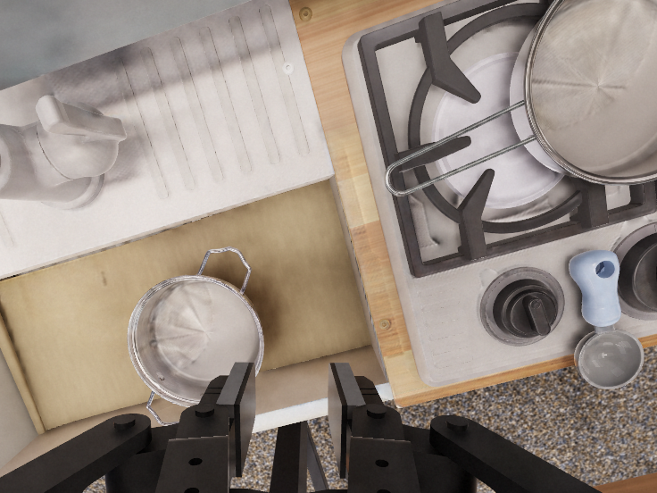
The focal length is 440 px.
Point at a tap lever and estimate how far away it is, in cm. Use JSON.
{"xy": [62, 132], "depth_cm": 18.0}
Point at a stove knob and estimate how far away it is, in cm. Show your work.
Pixel: (519, 306)
Endpoints: (525, 278), (525, 337)
Apparent span = 337 - 278 = 59 px
Actual span: about 3.5 cm
Depth = focal length * actual span / apparent span = 440 * 3.5 / 59 = 26.1 cm
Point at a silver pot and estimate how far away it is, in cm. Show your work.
Pixel: (205, 328)
Endpoints: (135, 370), (251, 301)
Apparent span = sqrt((251 - 135)^2 + (370 - 301)^2) = 135 px
Actual span: about 10.2 cm
Depth = focal length * actual span / apparent span = 440 * 10.2 / 135 = 33.2 cm
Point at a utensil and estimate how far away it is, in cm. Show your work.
Pixel: (600, 270)
Endpoints: (580, 253), (617, 387)
Apparent span = sqrt((617 - 580)^2 + (387 - 253)^2) = 139 px
Actual span: about 8.5 cm
Depth = focal length * actual span / apparent span = 440 * 8.5 / 139 = 26.9 cm
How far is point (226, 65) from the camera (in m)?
0.25
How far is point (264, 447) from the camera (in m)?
0.90
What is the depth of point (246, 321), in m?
0.34
